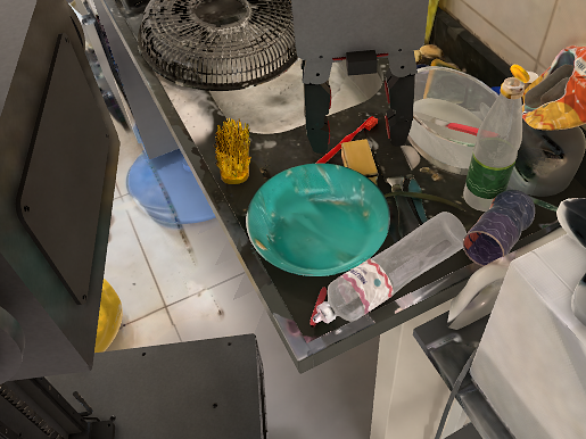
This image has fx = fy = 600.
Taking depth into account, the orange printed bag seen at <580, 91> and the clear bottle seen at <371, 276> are 15.5 in apart.
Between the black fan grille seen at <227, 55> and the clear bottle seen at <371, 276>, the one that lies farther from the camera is the black fan grille.
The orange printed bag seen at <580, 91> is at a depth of 32.5 in.
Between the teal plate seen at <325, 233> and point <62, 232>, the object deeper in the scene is the teal plate seen at <325, 233>.
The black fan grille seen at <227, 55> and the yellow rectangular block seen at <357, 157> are 14.0 in apart.
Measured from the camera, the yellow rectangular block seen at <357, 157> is 39.6 in away.
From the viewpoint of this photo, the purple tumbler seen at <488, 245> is 35.4 in away.
